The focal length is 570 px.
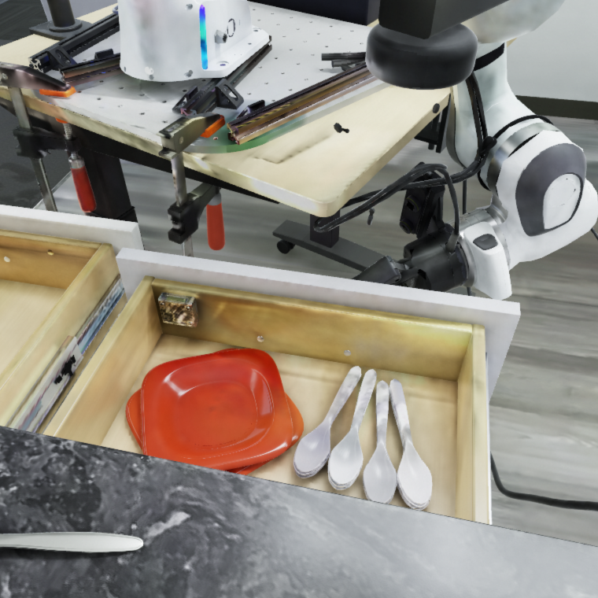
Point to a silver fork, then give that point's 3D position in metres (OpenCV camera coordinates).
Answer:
(79, 540), at (-0.135, 0.148, 0.352)

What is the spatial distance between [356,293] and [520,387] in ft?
3.592

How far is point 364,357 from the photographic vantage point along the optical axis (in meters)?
0.651

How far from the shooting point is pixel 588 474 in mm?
1343

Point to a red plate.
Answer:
(183, 425)

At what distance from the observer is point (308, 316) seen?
2.056ft

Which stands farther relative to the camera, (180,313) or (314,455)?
(180,313)

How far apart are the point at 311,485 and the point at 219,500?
192 mm

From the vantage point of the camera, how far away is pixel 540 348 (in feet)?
5.371

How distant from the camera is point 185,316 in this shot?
650 millimetres

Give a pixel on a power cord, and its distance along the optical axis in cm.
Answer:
(564, 503), 54.9 cm

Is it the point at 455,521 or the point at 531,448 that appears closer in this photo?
the point at 455,521

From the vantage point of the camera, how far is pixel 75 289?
2.110 ft

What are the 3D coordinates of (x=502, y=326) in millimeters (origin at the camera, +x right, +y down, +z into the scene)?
(210, 29, 593)

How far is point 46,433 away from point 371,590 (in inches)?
12.42

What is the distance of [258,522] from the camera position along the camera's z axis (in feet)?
1.202

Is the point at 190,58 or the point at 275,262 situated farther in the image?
the point at 275,262

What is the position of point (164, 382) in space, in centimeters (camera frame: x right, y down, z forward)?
(-14.6, 9.0, 62.2)

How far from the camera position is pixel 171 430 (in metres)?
0.589

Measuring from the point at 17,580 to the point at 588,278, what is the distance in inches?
74.61
